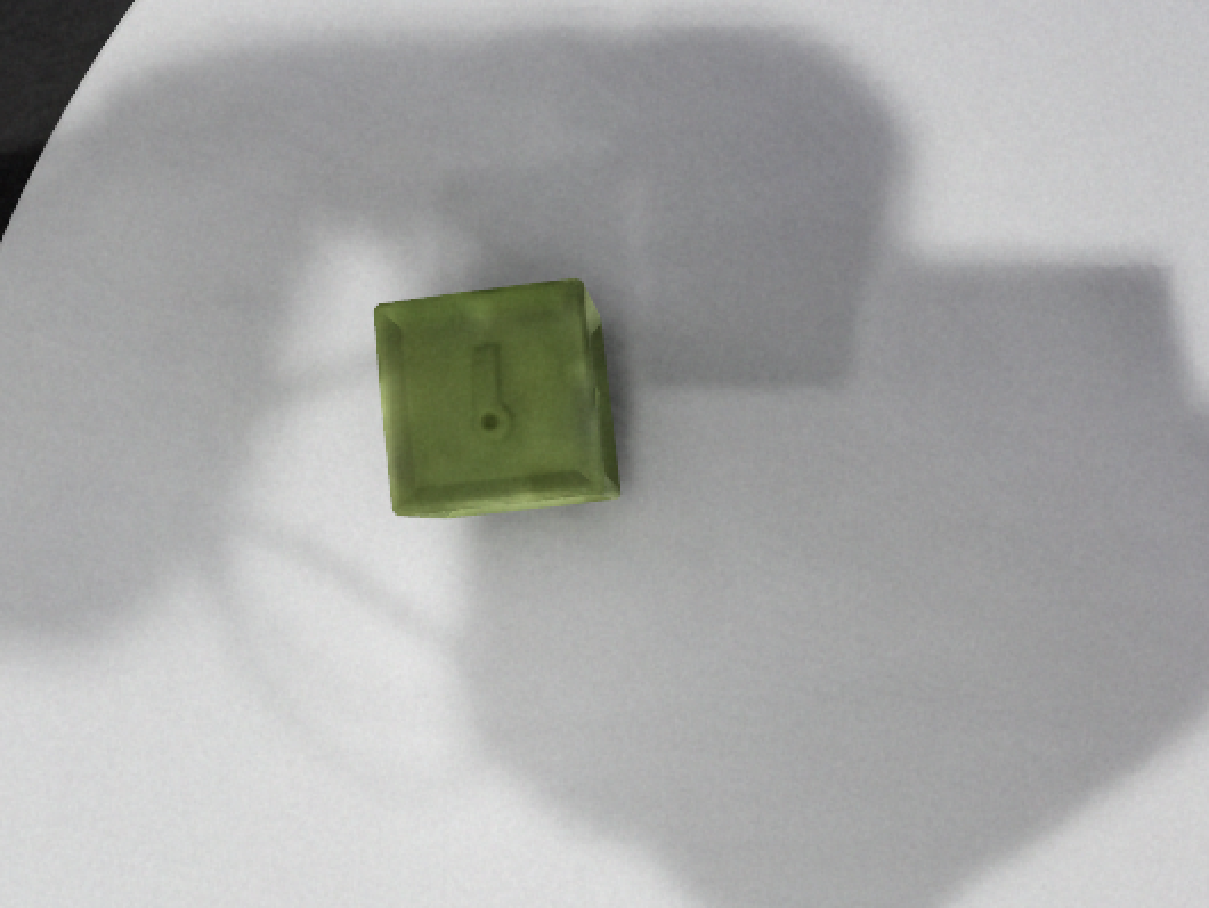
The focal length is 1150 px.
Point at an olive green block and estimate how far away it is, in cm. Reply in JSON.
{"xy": [530, 425], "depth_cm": 28.1}
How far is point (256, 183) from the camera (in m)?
0.342
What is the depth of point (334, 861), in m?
0.318
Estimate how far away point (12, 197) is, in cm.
111.5
